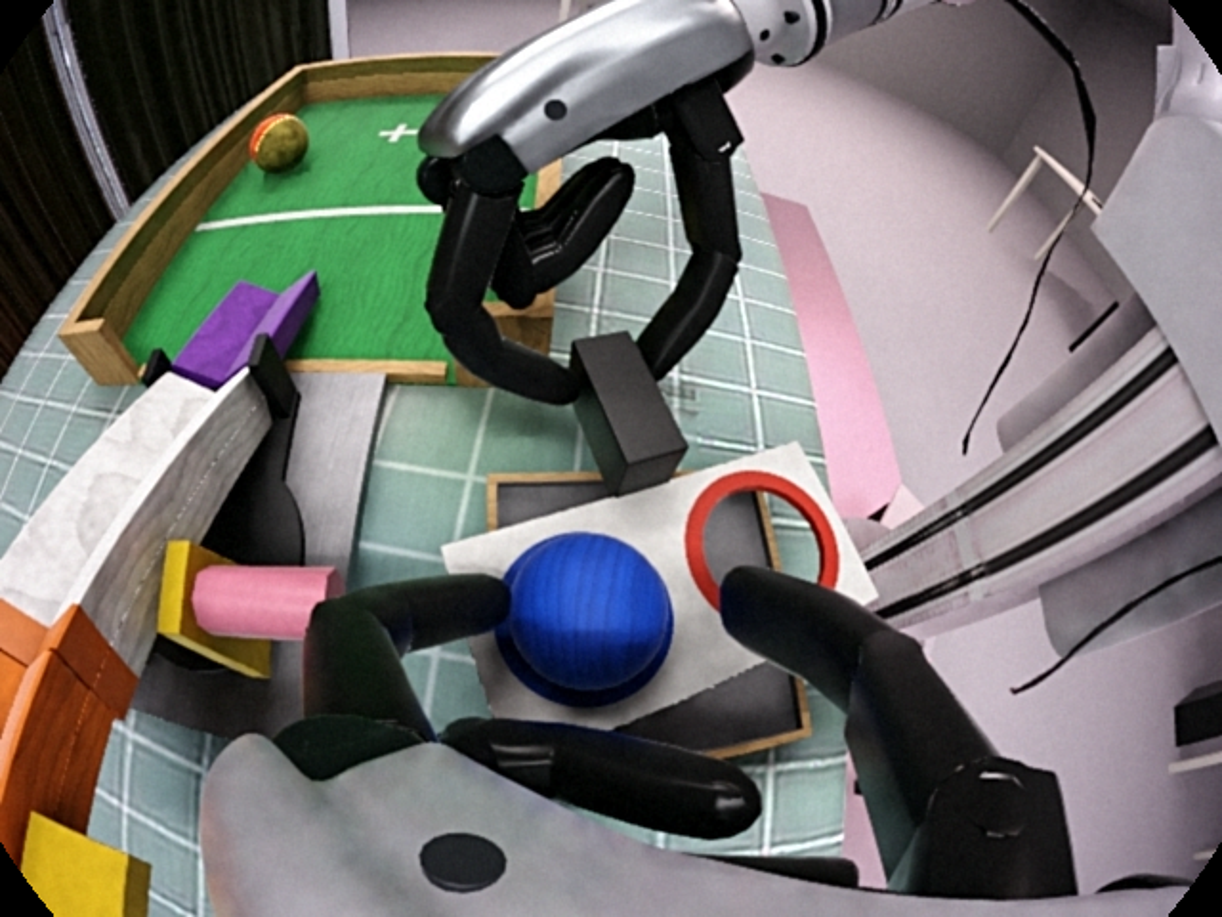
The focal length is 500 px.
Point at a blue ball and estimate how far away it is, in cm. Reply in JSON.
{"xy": [610, 593], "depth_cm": 10.9}
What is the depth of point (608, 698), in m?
0.123
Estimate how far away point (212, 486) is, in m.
0.137
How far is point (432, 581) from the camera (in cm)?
9.8
